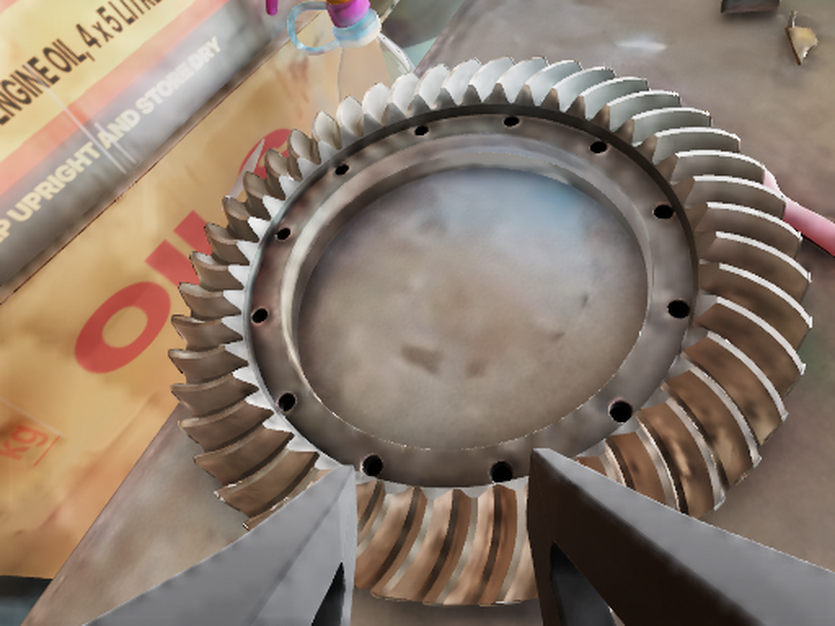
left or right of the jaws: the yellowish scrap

right

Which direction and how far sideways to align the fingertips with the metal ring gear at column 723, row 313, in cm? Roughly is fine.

11 cm to the right

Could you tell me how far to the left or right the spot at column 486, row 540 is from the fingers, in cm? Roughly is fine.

2 cm to the right

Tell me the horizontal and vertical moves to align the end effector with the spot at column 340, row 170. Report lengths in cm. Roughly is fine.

5 cm to the left, 4 cm up

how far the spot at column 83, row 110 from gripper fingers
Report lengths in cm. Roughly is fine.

about 43 cm

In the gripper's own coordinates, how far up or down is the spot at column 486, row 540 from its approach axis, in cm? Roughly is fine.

8 cm down

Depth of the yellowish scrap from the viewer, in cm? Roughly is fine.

about 30 cm

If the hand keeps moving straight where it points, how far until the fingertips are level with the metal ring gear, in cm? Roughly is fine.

about 11 cm

